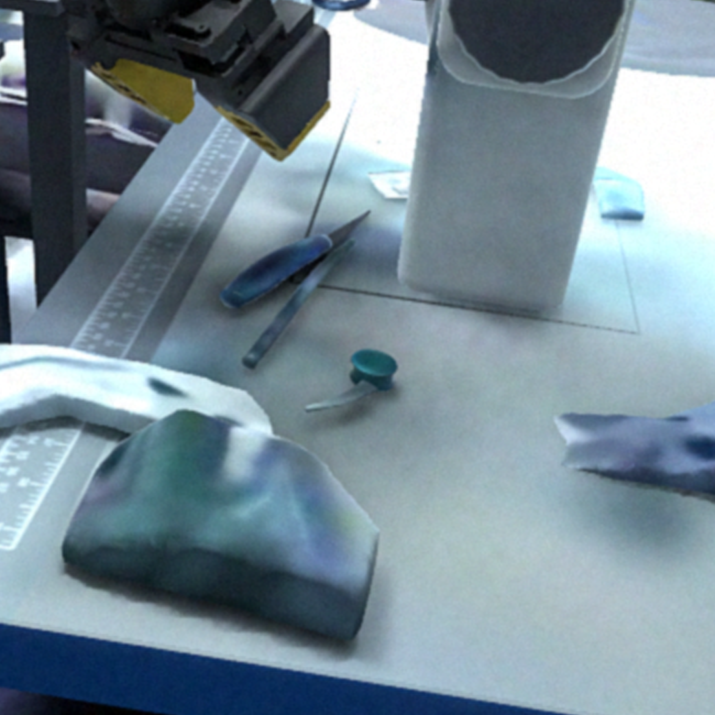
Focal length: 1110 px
camera range gap the white paper tag at (x=398, y=186) over the teal-green angular block at (x=197, y=484):
29.2 centimetres.
the white paper tag at (x=398, y=186) ↔ the teal-green angular block at (x=197, y=484) distance:
33.8 centimetres.
depth reading for the point at (x=351, y=277):
57.7 centimetres.
the point at (x=156, y=455)/the point at (x=400, y=143) farther from lens:
The point at (x=400, y=143).
